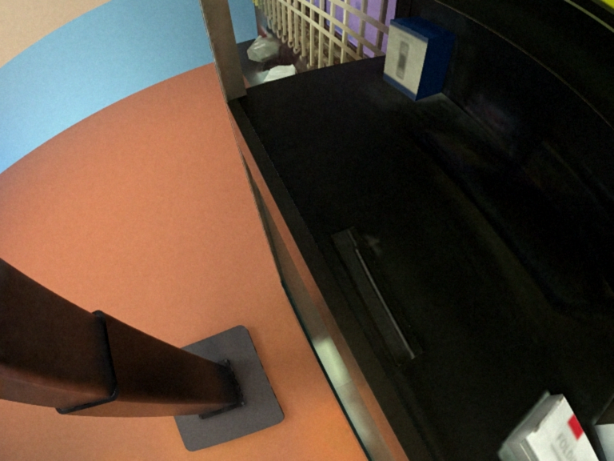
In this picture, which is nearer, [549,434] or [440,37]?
[549,434]

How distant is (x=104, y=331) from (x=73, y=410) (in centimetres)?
15.4

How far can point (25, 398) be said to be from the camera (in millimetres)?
237

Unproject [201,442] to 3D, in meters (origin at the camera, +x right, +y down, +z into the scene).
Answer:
(-0.398, 0.803, 0.903)

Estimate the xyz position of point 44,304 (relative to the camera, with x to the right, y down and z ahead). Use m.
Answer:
(-0.343, 0.097, 0.283)

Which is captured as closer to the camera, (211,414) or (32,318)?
(32,318)

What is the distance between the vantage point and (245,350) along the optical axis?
1.097 meters

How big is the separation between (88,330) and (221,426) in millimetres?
820

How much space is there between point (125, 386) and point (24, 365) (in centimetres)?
20.5

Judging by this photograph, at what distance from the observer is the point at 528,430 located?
0.567 ft

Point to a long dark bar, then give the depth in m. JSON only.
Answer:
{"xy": [399, 345], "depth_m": 0.227}

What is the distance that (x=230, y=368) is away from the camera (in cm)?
105.0

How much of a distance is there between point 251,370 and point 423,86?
106.9 centimetres

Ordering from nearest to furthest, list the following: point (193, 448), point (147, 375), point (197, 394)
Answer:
1. point (147, 375)
2. point (197, 394)
3. point (193, 448)

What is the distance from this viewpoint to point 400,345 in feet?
0.745

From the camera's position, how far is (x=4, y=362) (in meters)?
0.175

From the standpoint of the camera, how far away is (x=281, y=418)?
3.142 ft

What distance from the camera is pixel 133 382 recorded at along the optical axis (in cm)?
40.9
